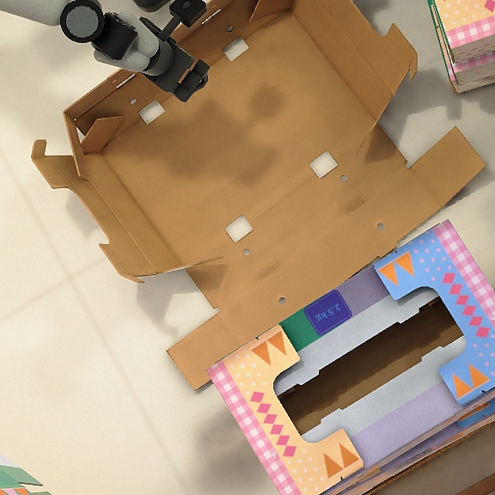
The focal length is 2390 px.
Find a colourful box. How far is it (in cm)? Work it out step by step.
Location: (418, 354)
Opposite edges: (325, 294), (418, 443)
Apparent size = √((418 − 325)² + (443 − 294)²) = 176 px
Actual size ≈ 25.8 cm
Distance = focal length × actual size ÷ apparent size = 2390 × 25.8 ÷ 176 = 350.4 cm
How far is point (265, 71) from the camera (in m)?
3.912
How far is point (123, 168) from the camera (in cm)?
393.6
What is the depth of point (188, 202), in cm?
390.4
